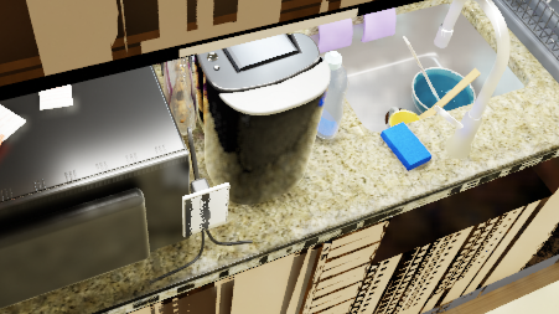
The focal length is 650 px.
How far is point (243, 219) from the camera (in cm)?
126.0
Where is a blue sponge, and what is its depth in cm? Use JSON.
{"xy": [402, 149], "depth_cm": 138.4}
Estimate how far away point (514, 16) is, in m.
1.686
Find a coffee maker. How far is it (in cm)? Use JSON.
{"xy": [237, 137], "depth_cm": 111.0}
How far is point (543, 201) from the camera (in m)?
1.735
